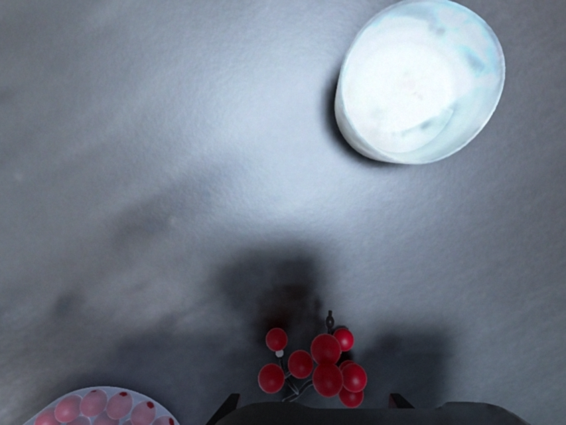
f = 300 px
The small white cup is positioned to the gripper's right.
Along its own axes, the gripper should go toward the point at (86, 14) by 10.5 cm left and 17.4 cm up.
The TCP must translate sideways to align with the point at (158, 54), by 7.4 cm left.
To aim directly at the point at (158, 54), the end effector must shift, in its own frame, up.
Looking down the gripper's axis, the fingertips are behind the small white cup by 2.0 cm.
